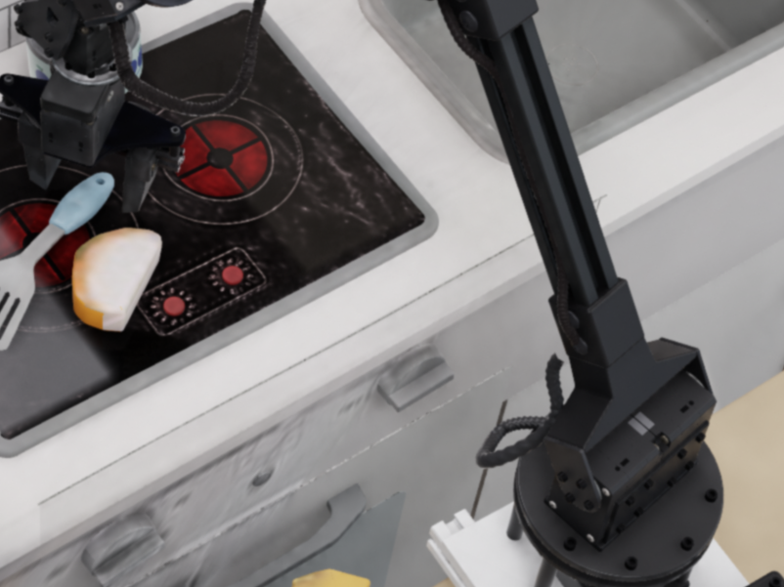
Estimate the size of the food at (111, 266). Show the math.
Real span ~ 5.7 cm
Opposite edges: (83, 322), (131, 228)
Span in the image = sqrt((131 - 83)**2 + (322 - 228)**2) = 106 px
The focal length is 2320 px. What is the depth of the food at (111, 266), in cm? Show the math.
Depth = focal length * real span / span in the image = 2320 * 5.7 / 106 = 124.8 cm
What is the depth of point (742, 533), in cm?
120.8
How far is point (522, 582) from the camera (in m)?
1.065
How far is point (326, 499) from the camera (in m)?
1.369
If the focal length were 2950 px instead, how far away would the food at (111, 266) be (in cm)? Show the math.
Depth = focal length * real span / span in the image = 2950 * 5.7 / 106 = 158.6 cm
